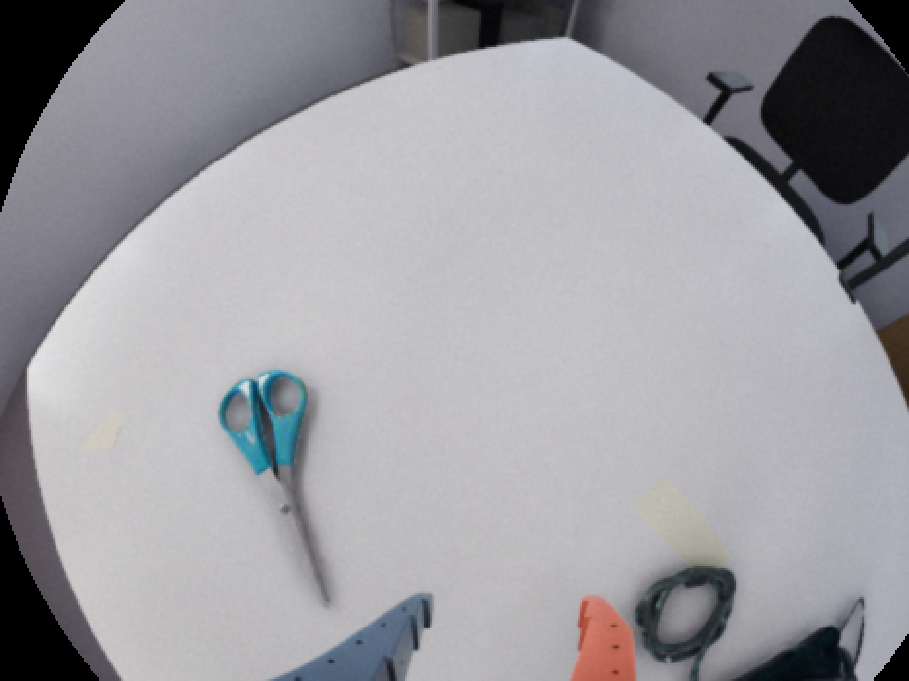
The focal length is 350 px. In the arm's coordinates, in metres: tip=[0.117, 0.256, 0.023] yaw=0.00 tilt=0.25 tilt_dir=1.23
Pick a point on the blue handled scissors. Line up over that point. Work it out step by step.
Blue handled scissors: pixel (283, 495)
Spot straight below the gripper: (469, 551)
Error right in the picture: about -0.098 m
Error up in the picture: about 0.022 m
Picture right, in the arm's axes = (cos(yaw), sin(yaw)) = (cos(0.00), sin(0.00)) = (1.000, 0.000)
Picture up, in the arm's axes = (-sin(yaw), cos(yaw)) = (0.000, 1.000)
Move = error right * picture right + error up * picture up = -0.098 * (1.000, 0.000) + 0.022 * (0.000, 1.000) = (-0.098, 0.022) m
New position = tip + move = (0.117, 0.256) + (-0.098, 0.022) = (0.019, 0.278) m
Distance to move = sqrt((-0.098)^2 + 0.022^2) = 0.100 m
Lined up already (within 0.02 m)? 0.100 >= 0.02, so no
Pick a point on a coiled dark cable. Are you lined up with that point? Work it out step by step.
Coiled dark cable: pixel (711, 633)
Spot straight below the gripper: (469, 551)
Error right in the picture: about 0.146 m
Error up in the picture: about -0.076 m
Picture right, in the arm's axes = (cos(yaw), sin(yaw)) = (cos(0.00), sin(0.00)) = (1.000, 0.000)
Picture up, in the arm's axes = (-sin(yaw), cos(yaw)) = (0.000, 1.000)
Move = error right * picture right + error up * picture up = 0.146 * (1.000, 0.000) + (-0.076) * (0.000, 1.000) = (0.146, -0.076) m
New position = tip + move = (0.117, 0.256) + (0.146, -0.076) = (0.263, 0.180) m
Distance to move = sqrt(0.146^2 + (-0.076)^2) = 0.165 m
Lined up (within 0.02 m)? 0.165 >= 0.02, so no
